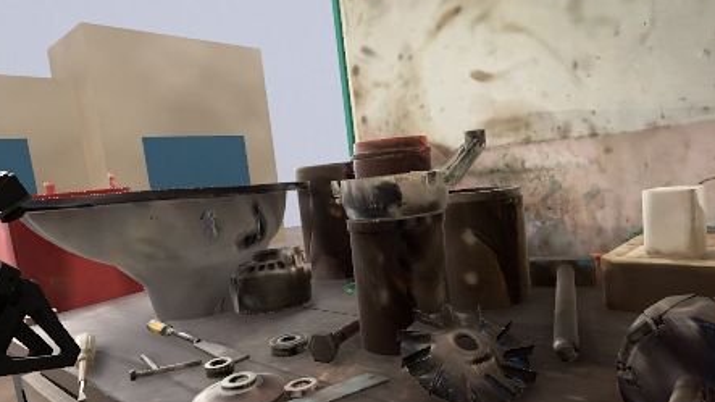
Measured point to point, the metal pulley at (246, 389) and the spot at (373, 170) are 0.416 meters apart.
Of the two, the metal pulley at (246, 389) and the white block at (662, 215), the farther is the white block.
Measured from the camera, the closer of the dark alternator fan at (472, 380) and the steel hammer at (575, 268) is the dark alternator fan.
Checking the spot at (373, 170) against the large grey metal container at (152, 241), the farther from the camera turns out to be the spot at (373, 170).
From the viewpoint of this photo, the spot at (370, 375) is 0.411 meters away.
